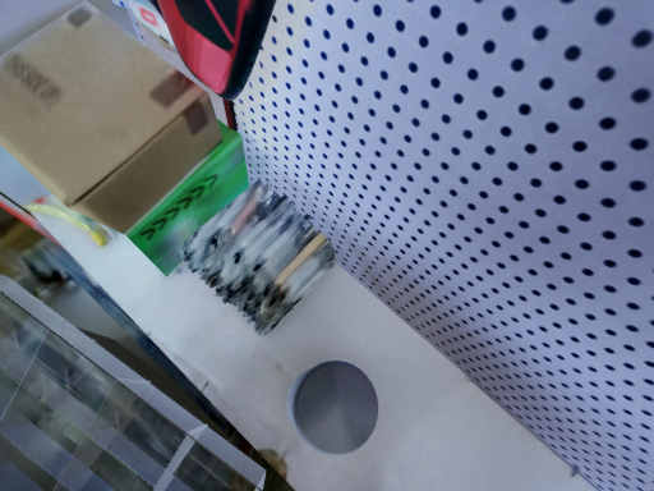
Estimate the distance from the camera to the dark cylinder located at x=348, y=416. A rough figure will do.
~0.25 meters
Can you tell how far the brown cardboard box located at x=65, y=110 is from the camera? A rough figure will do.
~0.31 meters
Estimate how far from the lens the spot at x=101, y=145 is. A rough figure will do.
~0.30 meters
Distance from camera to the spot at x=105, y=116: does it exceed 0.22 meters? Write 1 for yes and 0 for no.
1
